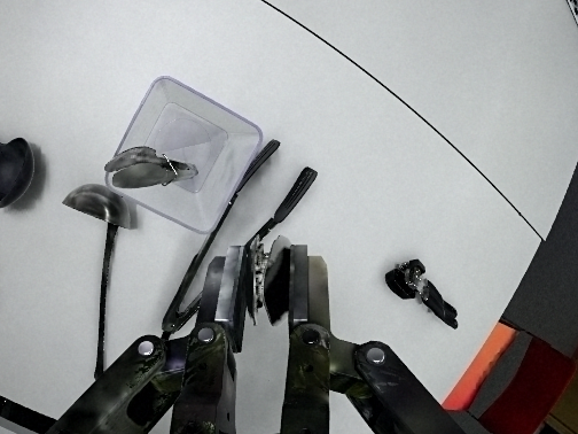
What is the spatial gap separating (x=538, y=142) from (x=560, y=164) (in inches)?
4.92

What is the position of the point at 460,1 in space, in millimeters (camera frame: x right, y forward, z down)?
(299, 488, -383)

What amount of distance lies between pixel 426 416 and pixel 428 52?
0.559 metres

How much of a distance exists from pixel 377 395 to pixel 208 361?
49 millimetres

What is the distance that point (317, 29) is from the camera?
43.7cm

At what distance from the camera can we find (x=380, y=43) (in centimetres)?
46.8

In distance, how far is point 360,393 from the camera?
0.098 metres

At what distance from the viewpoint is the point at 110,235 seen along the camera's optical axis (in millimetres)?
417

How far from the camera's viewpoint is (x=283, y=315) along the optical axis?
12.7cm

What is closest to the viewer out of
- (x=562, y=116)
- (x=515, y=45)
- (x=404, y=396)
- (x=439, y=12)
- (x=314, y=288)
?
(x=404, y=396)

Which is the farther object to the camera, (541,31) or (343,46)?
(541,31)

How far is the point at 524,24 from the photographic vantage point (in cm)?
54.2

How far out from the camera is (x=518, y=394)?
1184 mm

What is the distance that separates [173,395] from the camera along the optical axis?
10.4 centimetres

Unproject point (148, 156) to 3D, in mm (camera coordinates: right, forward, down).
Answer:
(-133, 312, -57)

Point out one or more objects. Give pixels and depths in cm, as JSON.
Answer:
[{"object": "black ladle", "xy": [1, 184], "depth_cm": 35.0}, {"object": "red chair", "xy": [508, 412], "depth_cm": 116.9}]

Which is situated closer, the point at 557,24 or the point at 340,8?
the point at 340,8

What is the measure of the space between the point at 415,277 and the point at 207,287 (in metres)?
0.503
